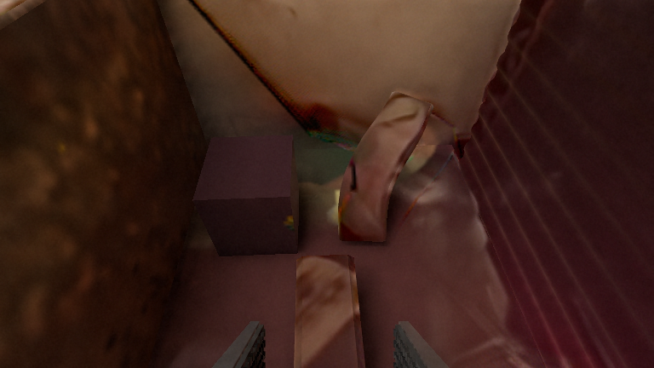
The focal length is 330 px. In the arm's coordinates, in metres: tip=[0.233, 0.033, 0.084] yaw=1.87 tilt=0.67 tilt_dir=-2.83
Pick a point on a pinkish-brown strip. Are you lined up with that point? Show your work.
Pinkish-brown strip: pixel (365, 206)
Where the gripper would land, going straight down: (329, 353)
Gap right in the picture ≈ 0.029 m
Gap up in the picture ≈ 0.106 m
Picture right, in the arm's axes = (cos(yaw), sin(yaw)) = (cos(1.87), sin(1.87)) = (-0.295, 0.956)
Picture up, in the arm's axes = (-sin(yaw), cos(yaw)) = (-0.956, -0.295)
Move = gap right × picture right + gap up × picture up = 0.029 × (-0.295, 0.956) + 0.106 × (-0.956, -0.295) = (-0.110, -0.004) m
Goal = tip + move = (0.233, 0.033) + (-0.110, -0.004) = (0.123, 0.029) m
Distance to move = √((-0.110)² + (-0.004)²) = 0.110 m
Lined up (within 0.02 m)? 0.110 ≥ 0.02, so no
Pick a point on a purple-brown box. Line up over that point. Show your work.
Purple-brown box: pixel (257, 222)
Where the gripper would land, going straight down: (329, 353)
Gap right in the picture ≈ -0.047 m
Gap up in the picture ≈ 0.084 m
Picture right, in the arm's axes = (cos(yaw), sin(yaw)) = (cos(1.87), sin(1.87)) = (-0.295, 0.956)
Picture up, in the arm's axes = (-sin(yaw), cos(yaw)) = (-0.956, -0.295)
Move = gap right × picture right + gap up × picture up = -0.047 × (-0.295, 0.956) + 0.084 × (-0.956, -0.295) = (-0.066, -0.070) m
Goal = tip + move = (0.233, 0.033) + (-0.066, -0.070) = (0.167, -0.037) m
Distance to move = √((-0.066)² + (-0.070)²) = 0.096 m
Already lined up (within 0.02 m)? 0.096 ≥ 0.02, so no
